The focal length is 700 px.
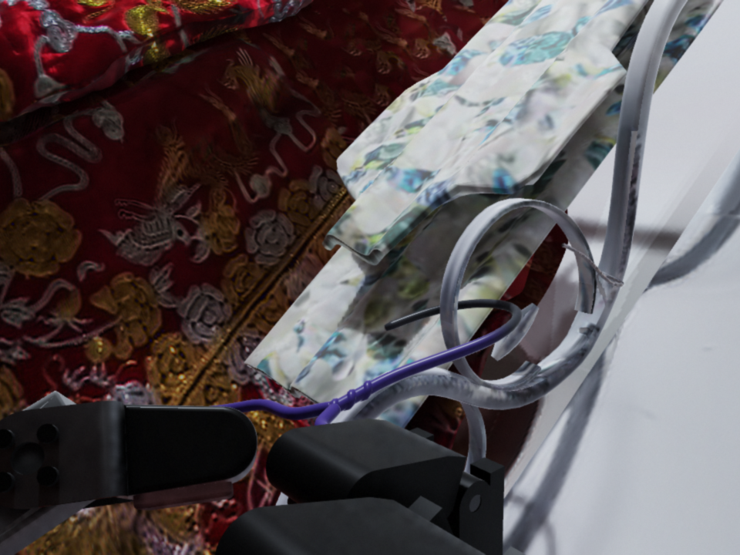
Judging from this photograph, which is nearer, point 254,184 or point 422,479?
point 422,479

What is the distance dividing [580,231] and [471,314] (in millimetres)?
73

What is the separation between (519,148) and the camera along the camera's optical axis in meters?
0.38

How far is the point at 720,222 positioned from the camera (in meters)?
0.35

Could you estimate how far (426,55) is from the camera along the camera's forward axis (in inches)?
24.42

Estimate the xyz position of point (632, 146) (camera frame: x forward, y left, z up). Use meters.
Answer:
(0.342, -0.128, 0.064)

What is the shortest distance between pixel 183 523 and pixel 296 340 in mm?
151

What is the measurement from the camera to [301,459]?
0.14 meters

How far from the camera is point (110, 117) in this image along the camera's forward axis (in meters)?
0.45

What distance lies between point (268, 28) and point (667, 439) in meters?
0.41

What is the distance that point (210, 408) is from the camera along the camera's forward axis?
15.1cm

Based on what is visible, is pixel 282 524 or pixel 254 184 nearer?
pixel 282 524

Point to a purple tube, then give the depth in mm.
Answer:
(327,412), 237 mm

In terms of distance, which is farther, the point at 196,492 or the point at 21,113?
the point at 21,113

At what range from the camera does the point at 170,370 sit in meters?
0.47

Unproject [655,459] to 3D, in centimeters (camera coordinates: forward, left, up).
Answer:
(28.2, -11.5, -7.3)

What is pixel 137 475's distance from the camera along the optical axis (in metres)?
0.14

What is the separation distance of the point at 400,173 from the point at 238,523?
13.35 inches
